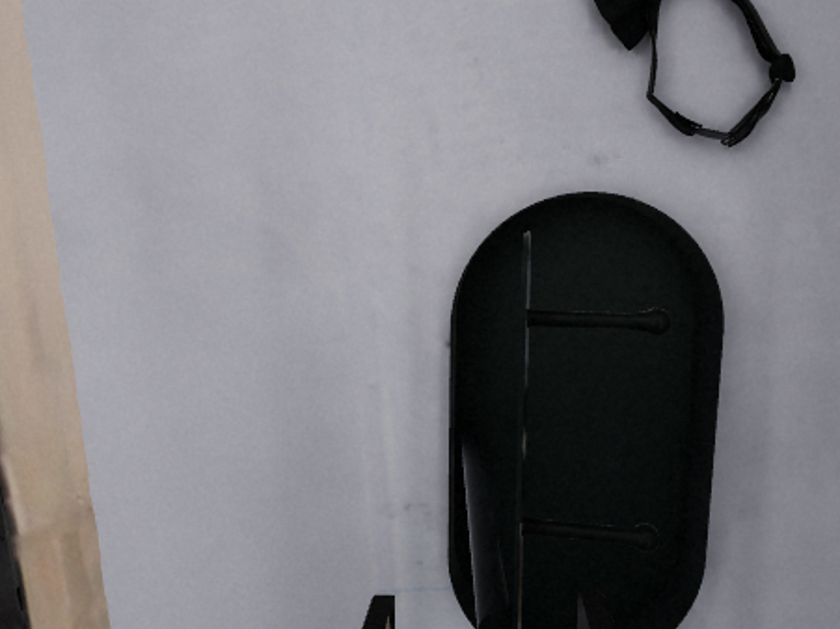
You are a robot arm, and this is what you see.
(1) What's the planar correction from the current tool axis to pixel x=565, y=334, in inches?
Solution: right 2.1 and up 2.2
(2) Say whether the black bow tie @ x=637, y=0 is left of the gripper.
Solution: no
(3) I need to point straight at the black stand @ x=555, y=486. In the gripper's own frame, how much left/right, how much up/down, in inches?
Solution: right 1.9 and down 1.8
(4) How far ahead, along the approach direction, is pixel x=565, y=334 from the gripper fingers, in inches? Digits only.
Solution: 6.8
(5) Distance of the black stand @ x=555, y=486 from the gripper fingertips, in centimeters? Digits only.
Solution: 18.6
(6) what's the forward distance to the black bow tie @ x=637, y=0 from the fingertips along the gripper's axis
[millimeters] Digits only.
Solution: 166
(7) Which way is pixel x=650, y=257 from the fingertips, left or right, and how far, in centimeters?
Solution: right 10.4
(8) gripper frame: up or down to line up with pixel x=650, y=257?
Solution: up
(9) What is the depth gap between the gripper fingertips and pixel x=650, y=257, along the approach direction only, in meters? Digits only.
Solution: 0.174
